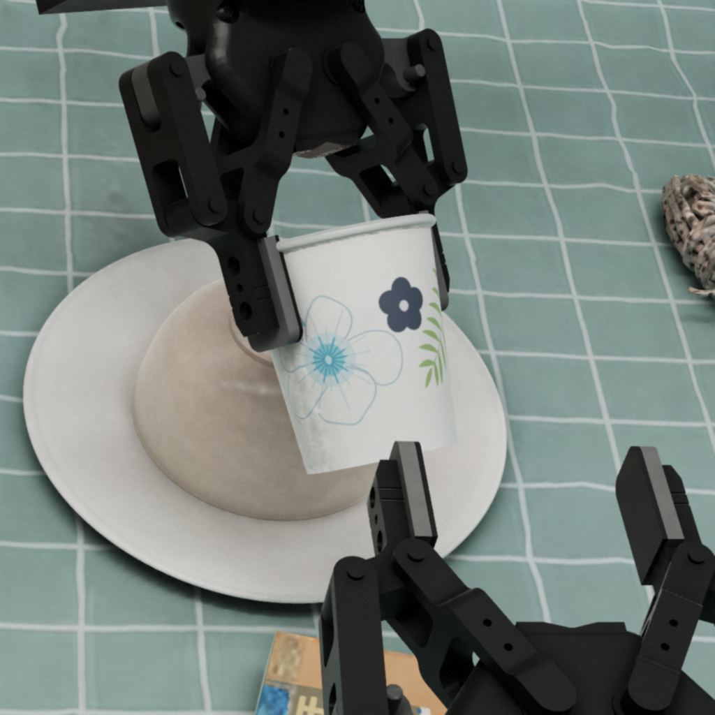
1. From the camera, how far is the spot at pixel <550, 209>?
The camera is 40.7 inches from the spot at pixel <550, 209>.
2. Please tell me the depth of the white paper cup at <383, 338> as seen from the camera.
Looks like 28.5 inches.
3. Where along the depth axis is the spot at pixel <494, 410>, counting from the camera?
It's roughly 36.0 inches from the lens.
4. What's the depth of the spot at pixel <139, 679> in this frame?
The depth is 31.6 inches.
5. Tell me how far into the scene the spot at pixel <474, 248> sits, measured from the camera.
It's 39.5 inches away.
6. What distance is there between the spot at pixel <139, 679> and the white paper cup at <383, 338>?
Just about 6.9 inches.
